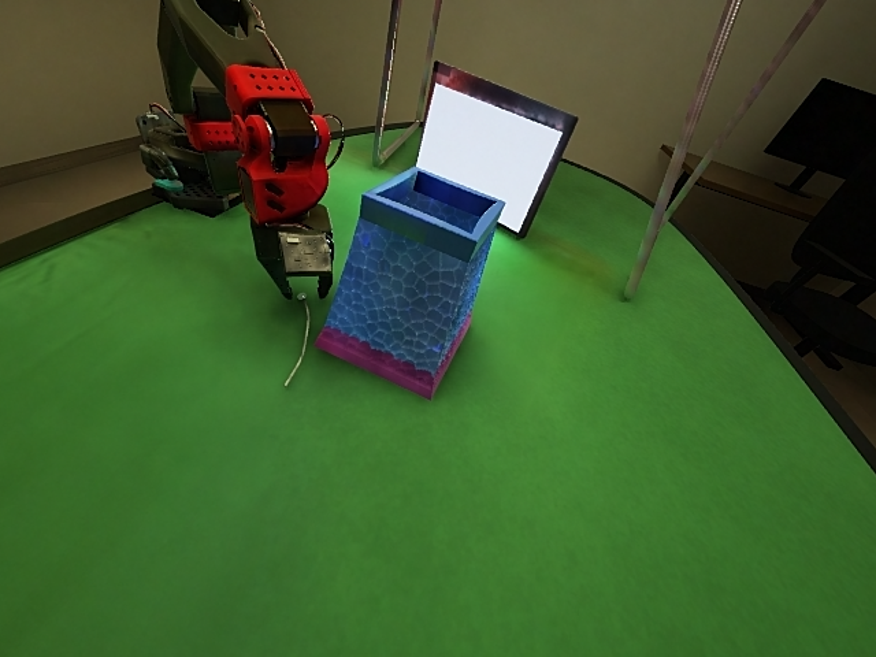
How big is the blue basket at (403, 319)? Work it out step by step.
Actual size ≈ 18.9 cm
Opposite edges: (378, 376), (442, 177)
Apparent size = √((442 - 378)² + (376 - 177)²) = 209 px
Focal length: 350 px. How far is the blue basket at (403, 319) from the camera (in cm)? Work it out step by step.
Distance = focal length × actual size / apparent size = 350 × 18.9 / 209 = 31.7 cm
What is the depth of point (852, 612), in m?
0.275
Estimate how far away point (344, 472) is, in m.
0.259
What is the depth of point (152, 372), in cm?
27.8
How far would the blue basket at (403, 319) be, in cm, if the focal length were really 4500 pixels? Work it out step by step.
Distance = focal length × actual size / apparent size = 4500 × 18.9 / 209 = 406.9 cm
